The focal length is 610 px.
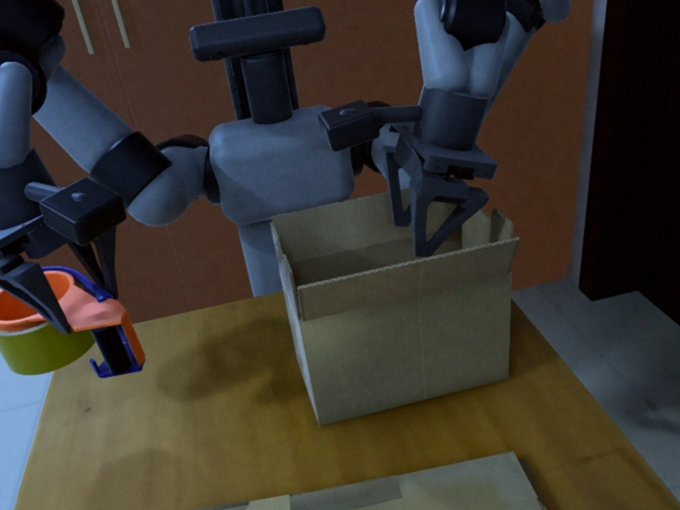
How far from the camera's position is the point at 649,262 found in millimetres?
1840

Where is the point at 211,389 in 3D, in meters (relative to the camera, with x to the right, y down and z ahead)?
(-0.140, 0.146, 0.659)

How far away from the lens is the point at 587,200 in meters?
1.812

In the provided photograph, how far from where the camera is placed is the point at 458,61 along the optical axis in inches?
19.10

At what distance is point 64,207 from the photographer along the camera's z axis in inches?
16.40

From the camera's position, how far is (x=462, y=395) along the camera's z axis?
60.8 cm

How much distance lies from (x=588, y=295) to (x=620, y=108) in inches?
23.91

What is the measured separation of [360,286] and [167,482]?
0.259 meters

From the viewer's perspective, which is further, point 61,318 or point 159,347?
point 159,347

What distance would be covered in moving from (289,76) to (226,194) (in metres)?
0.220

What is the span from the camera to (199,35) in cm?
78.0

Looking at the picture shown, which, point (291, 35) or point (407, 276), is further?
point (291, 35)

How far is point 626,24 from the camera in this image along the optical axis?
4.868 ft

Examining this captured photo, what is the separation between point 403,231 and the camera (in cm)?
62.7

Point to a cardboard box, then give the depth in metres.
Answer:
(370, 309), 0.537 metres

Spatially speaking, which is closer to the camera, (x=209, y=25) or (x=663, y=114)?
(x=209, y=25)

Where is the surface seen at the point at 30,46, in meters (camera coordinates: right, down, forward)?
(-0.239, -0.160, 0.463)

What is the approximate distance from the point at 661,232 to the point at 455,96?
1522 mm
